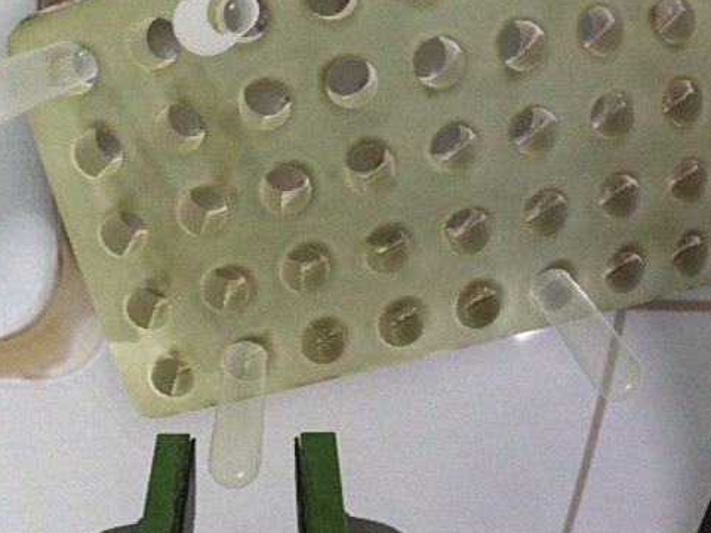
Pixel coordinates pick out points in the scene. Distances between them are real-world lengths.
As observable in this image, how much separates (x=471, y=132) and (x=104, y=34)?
9.0 centimetres

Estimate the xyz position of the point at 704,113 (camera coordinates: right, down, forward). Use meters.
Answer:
(0.092, -0.041, 0.177)

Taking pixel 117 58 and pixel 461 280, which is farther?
pixel 461 280

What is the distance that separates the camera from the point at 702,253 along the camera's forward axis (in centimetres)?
19.6

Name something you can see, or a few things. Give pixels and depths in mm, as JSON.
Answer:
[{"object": "translucent tube", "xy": [242, 379], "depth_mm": 173}]

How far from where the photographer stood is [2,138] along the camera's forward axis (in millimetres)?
188

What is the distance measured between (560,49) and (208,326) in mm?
113

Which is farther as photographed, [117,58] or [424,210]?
[424,210]

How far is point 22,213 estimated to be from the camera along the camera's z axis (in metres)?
0.197

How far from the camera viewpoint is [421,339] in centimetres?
19.5

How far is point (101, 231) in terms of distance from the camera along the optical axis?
178 millimetres

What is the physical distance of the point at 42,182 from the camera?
0.194 metres

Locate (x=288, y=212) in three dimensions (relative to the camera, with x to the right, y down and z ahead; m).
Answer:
(-0.016, -0.013, 0.180)

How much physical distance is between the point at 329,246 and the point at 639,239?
0.273 feet

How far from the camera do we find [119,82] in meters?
0.163

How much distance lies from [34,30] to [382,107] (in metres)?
0.085

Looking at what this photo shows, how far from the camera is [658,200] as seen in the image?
18.5 cm
